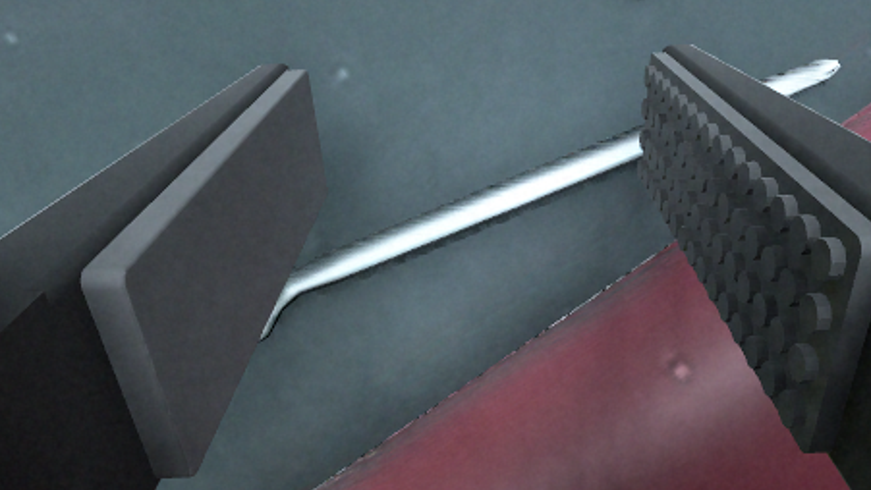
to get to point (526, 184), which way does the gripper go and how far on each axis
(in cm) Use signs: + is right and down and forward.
[0.9, 1.4, 0.7]
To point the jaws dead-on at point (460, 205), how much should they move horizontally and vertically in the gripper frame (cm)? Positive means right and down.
[-0.3, 1.7]
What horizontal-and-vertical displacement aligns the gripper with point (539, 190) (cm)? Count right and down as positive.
[1.1, 1.5]
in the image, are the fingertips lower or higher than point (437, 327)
higher
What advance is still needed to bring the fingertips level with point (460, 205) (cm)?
0.5
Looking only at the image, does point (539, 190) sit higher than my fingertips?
no
